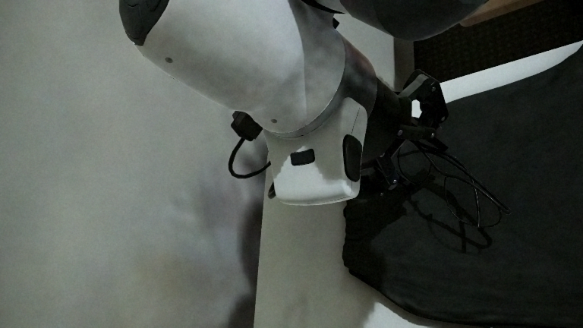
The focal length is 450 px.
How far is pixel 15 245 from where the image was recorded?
0.605 meters

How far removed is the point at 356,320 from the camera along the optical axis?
0.553m

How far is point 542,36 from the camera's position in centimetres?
146.0

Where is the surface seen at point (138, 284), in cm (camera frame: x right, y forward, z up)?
(-24.9, 73.4, -19.6)

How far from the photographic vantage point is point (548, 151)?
452mm

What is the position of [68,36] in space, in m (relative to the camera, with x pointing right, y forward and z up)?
(-0.355, 0.718, 0.204)

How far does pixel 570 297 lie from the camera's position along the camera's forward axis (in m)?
0.404

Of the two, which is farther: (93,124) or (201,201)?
(201,201)

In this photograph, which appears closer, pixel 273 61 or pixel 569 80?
pixel 273 61

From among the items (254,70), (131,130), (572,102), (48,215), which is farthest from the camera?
(131,130)

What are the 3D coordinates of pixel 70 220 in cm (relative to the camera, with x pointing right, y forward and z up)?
(-32.7, 66.8, -8.4)

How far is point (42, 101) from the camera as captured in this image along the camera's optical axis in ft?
2.191

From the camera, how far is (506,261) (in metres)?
0.446

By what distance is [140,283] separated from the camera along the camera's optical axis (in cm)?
73.7

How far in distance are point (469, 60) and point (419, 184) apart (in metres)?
1.235

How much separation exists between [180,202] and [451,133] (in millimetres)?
506

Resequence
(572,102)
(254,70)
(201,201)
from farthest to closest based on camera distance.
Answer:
(201,201) > (572,102) > (254,70)

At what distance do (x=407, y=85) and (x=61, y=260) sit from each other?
538mm

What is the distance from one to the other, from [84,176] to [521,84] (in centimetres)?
61.6

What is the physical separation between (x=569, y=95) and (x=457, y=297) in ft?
0.768

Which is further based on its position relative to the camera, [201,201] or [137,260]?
[201,201]

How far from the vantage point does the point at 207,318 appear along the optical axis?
0.829 meters

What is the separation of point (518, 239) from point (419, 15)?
0.323m
